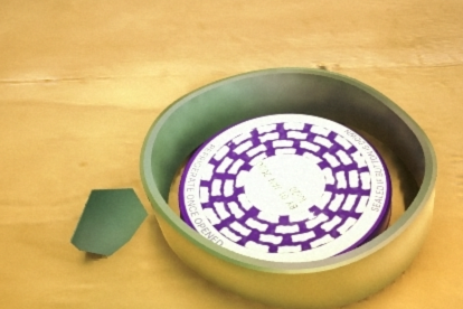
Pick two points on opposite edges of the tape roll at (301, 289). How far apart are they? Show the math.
Actual span ≈ 7.6 cm
Edges: (144, 188), (435, 188)
Apparent span = 435 - 144 = 291 px
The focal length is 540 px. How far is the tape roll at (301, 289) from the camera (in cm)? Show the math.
Distance = focal length · actual span / apparent span = 540 · 7.6 / 291 = 14.1 cm
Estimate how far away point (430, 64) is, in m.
0.217
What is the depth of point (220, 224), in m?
0.157
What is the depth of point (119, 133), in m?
0.196
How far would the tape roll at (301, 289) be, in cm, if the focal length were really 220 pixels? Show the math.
Distance = focal length · actual span / apparent span = 220 · 7.6 / 291 = 5.7 cm
